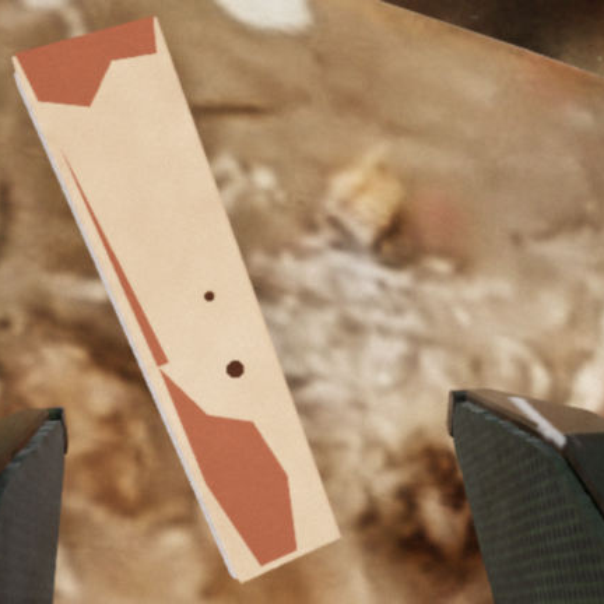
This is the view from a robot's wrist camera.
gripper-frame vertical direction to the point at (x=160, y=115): up
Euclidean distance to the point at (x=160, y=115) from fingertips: 4.4cm
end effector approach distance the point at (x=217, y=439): 0.7cm
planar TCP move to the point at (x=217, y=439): 0.5cm left / 0.7cm down
